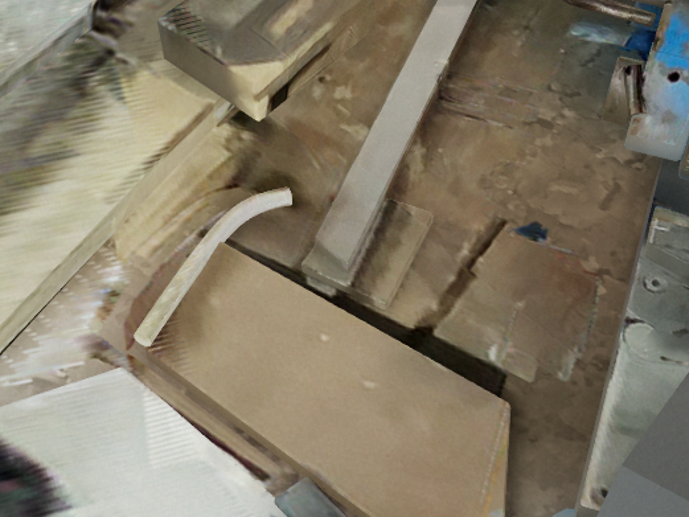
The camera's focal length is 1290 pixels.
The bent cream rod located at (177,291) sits 58cm from the camera.
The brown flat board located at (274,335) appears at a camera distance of 58cm.
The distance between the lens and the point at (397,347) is 57cm.
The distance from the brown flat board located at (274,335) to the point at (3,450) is 13cm.
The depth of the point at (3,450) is 55cm.
